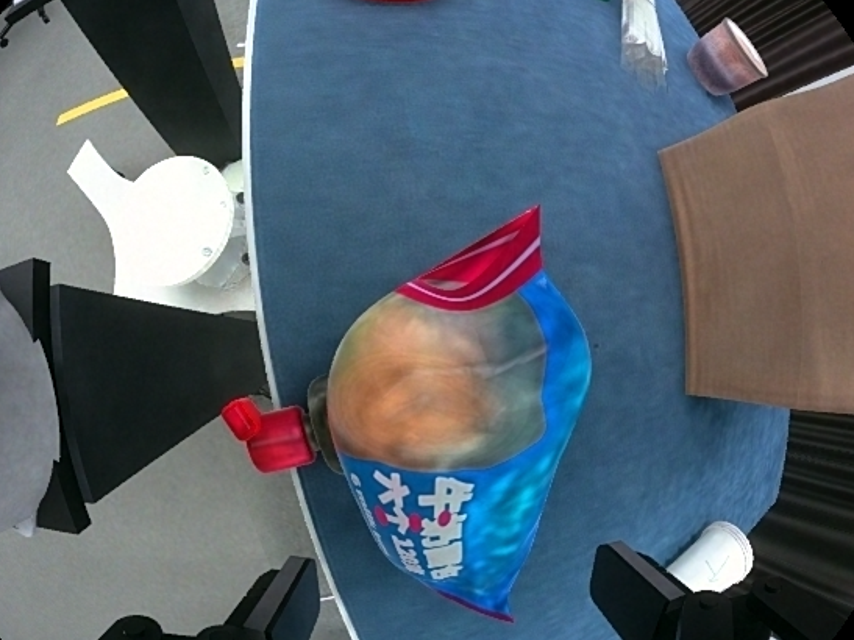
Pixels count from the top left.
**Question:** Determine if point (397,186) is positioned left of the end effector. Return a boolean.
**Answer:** True

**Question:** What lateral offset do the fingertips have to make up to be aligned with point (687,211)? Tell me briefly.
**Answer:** Looks like 0.203m right.

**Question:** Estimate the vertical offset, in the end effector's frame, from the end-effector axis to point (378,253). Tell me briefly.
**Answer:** It's 0.123m up in the gripper's frame.

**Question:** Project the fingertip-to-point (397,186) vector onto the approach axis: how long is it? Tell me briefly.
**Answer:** About 0.082m along the axis.

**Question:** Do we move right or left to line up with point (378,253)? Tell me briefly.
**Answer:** Hmm, left.

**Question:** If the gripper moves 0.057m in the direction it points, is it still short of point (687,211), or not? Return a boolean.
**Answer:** True

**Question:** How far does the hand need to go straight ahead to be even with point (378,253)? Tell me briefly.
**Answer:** About 0.083m.

